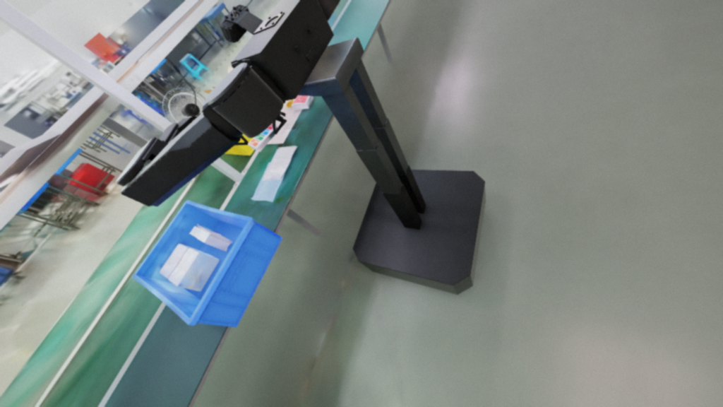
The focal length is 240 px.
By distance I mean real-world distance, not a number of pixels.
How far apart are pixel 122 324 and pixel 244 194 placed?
77.3 centimetres

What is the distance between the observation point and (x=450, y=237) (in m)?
1.158

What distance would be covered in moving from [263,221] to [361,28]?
137.0cm

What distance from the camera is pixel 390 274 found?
1.332 m

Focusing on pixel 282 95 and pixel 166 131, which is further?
pixel 166 131

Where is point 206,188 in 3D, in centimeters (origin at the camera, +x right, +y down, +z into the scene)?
(-87.8, -8.6, 137.7)

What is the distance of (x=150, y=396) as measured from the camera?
823 millimetres

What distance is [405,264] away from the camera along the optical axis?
3.882 ft

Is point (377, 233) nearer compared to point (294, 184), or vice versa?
point (294, 184)

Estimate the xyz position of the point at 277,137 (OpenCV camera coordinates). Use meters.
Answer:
(-0.452, -0.356, 1.312)

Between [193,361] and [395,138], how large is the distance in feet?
3.400

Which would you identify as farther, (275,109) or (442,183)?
(442,183)

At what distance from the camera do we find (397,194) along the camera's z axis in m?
0.980

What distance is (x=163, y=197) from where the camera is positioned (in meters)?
0.645

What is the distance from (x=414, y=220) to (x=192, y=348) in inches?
39.03

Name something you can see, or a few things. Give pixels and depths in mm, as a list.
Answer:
- flat white bag (277, 170): 1139 mm
- white bags (199, 264): 942 mm

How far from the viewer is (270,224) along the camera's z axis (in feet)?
3.279

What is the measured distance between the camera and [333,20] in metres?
1.839
